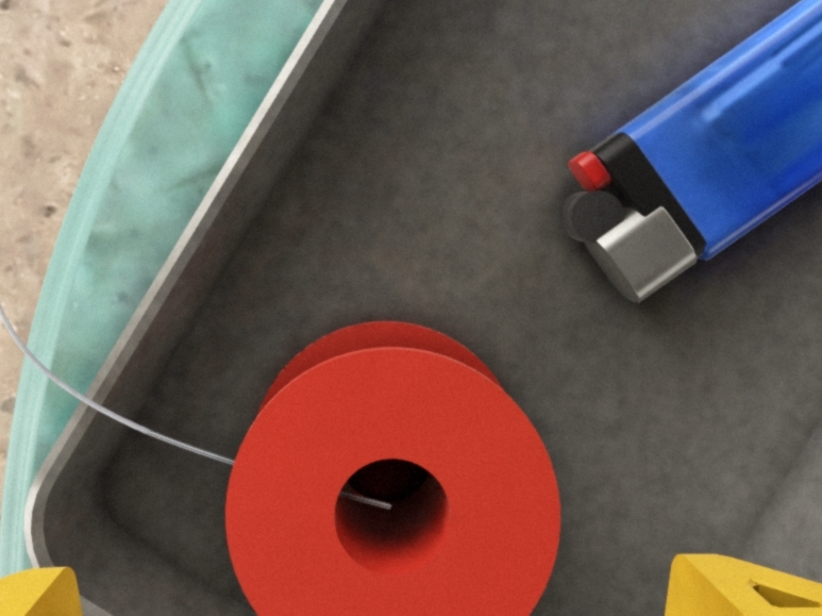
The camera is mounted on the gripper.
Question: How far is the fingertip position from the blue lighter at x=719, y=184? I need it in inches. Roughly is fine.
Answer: about 3 inches

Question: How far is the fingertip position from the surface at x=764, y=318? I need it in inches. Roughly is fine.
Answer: about 3 inches

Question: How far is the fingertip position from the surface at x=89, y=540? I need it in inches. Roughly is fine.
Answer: about 2 inches

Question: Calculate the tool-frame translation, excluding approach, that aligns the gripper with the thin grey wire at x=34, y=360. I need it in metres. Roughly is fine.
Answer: left by 0.05 metres / up by 0.01 metres

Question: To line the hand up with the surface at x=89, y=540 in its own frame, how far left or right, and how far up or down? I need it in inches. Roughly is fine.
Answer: left by 2 inches / down by 1 inch

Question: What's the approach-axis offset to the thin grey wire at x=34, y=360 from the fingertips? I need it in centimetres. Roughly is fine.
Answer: about 3 centimetres

